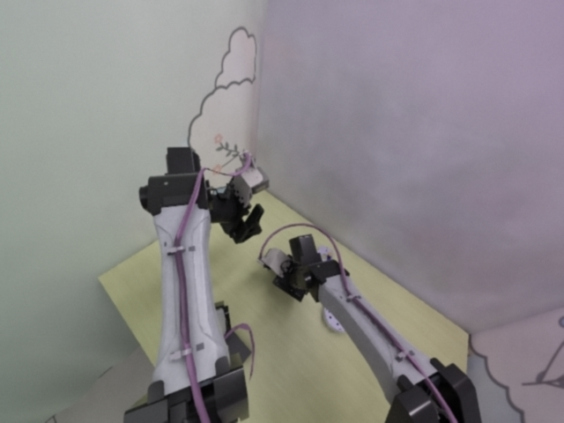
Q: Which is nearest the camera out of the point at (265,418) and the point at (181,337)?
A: The point at (181,337).
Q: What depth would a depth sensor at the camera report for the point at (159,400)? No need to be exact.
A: 6 inches.
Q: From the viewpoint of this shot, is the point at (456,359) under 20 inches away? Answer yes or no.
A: No.
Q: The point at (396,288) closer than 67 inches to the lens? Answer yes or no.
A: Yes.
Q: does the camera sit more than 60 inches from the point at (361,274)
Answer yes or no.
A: No.
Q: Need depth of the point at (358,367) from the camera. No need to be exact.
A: 22 inches.
